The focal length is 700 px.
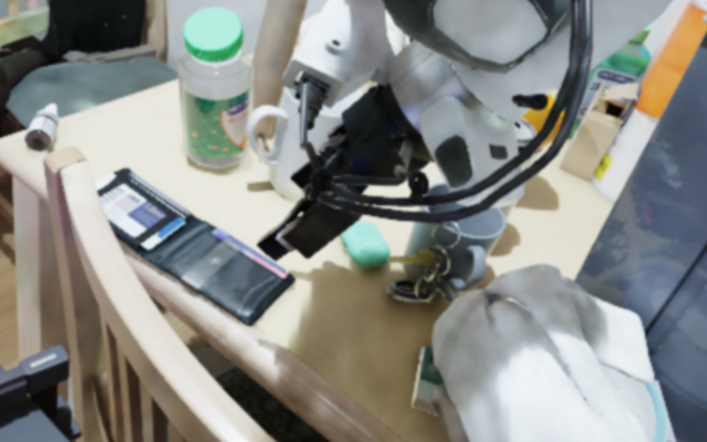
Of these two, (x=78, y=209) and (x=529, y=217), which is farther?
(x=529, y=217)

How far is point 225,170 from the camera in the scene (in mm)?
808

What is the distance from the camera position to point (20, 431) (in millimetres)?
505

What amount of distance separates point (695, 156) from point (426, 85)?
24.8 centimetres

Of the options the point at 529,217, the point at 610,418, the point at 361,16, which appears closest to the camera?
the point at 361,16

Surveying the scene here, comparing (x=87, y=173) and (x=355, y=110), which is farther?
(x=87, y=173)

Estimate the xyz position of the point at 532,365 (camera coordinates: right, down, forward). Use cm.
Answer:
(13.5, 10.9, 54.0)

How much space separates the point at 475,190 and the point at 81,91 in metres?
1.24

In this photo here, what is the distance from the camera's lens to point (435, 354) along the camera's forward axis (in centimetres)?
57.0

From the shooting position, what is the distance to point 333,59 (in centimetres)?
43.3

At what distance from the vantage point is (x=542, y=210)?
3.022ft

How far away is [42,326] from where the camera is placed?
0.91 meters

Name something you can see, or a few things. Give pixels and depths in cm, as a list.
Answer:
- green-lidded jar (223, 136): 76.2 cm
- keys (424, 294): 70.9 cm
- white cloth (503, 385): 53.6 cm
- small cardboard box (594, 122): 96.3 cm
- black wallet (209, 258): 67.2 cm

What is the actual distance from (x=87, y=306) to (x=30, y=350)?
28.7 centimetres

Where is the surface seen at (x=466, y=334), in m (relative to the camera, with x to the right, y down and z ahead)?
(0.089, 0.090, 0.564)

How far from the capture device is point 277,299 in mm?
671

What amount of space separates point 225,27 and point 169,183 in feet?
0.60

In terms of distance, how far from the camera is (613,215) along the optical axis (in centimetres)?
63.7
